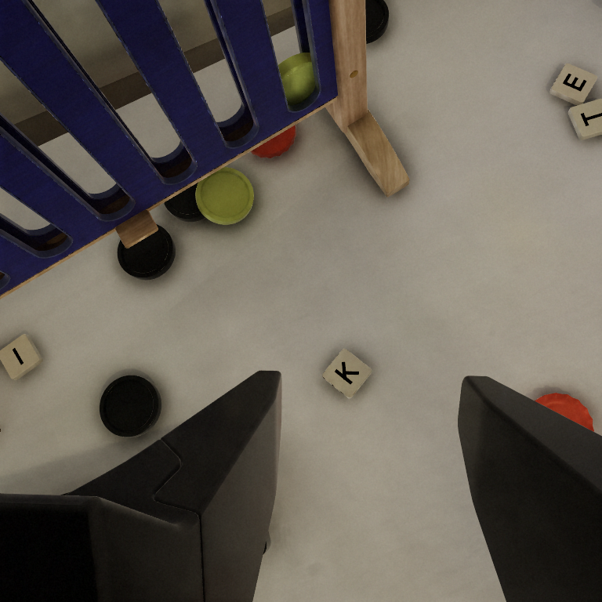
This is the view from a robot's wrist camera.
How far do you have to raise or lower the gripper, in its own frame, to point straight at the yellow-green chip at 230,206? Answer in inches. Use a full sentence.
The TCP, moving up or down in the gripper frame to center on the yellow-green chip at 230,206, needs to go 0.7 in down.
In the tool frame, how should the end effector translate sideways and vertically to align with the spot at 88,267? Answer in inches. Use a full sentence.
In gripper coordinates, pointing the fingers straight at the spot at 88,267 calls for a shift of 5.6 in left and 2.1 in down.
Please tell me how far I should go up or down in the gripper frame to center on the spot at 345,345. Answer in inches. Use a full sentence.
The gripper's vertical error to the spot at 345,345, expressed in its own frame, is 3.3 in down.
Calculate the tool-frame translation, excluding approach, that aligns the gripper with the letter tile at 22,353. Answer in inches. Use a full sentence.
To center the letter tile at 22,353 on the tool axis, the gripper moves 6.9 in left and 3.7 in down.
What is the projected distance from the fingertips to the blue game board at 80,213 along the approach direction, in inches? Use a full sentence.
The forward offset of the blue game board at 80,213 from the gripper's fingertips along the gripper's pointing direction is 7.1 in.
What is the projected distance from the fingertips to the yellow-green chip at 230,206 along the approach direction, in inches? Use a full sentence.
The forward offset of the yellow-green chip at 230,206 from the gripper's fingertips along the gripper's pointing direction is 9.9 in.
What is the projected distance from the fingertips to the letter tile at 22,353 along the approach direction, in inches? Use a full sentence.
The forward offset of the letter tile at 22,353 from the gripper's fingertips along the gripper's pointing direction is 8.6 in.
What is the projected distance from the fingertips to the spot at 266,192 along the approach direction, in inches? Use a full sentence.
The forward offset of the spot at 266,192 from the gripper's fingertips along the gripper's pointing direction is 10.4 in.
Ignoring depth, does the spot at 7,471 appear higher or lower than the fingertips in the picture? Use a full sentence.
The spot at 7,471 is lower in the picture.
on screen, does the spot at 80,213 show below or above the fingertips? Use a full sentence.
In the photo, the spot at 80,213 is above the fingertips.
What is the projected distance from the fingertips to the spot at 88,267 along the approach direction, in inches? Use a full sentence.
The forward offset of the spot at 88,267 from the gripper's fingertips along the gripper's pointing direction is 9.8 in.
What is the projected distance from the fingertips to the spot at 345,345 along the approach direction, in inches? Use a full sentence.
The forward offset of the spot at 345,345 from the gripper's fingertips along the gripper's pointing direction is 8.3 in.
